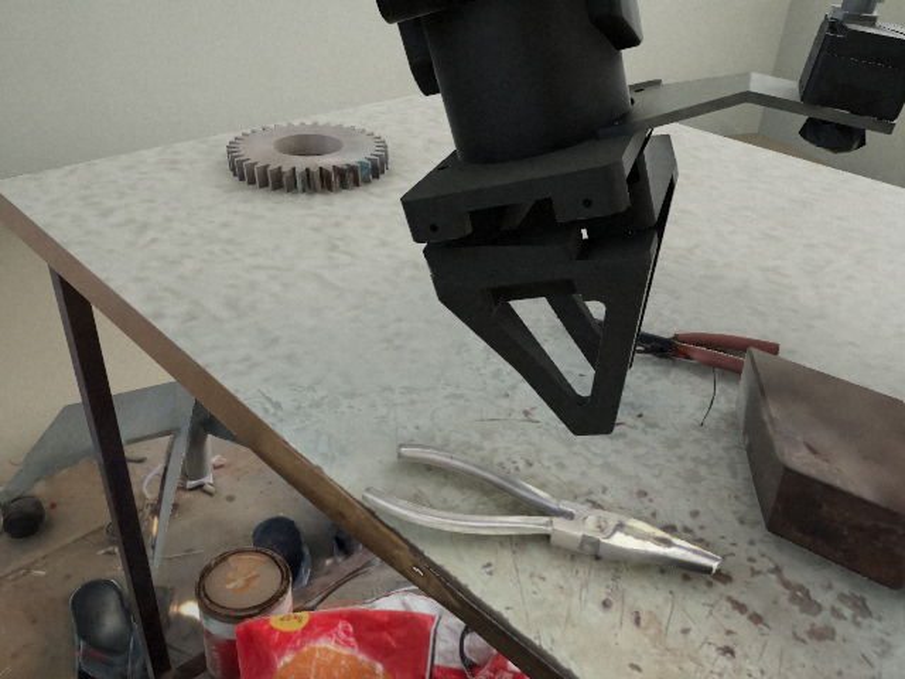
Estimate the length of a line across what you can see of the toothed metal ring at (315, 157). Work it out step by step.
Real span ≈ 13.4 cm
Edges: (228, 157), (388, 157)
Span in pixels = 388 - 228 = 160 px
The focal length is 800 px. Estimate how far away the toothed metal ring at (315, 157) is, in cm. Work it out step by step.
Distance from the camera = focal length * real span / span in pixels = 800 * 13.4 / 160 = 67.0 cm
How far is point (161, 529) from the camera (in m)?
1.22
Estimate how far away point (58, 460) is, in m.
1.44
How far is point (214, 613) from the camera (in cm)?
86.4
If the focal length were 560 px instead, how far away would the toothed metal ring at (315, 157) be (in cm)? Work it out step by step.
Distance from the camera = focal length * real span / span in pixels = 560 * 13.4 / 160 = 46.9 cm
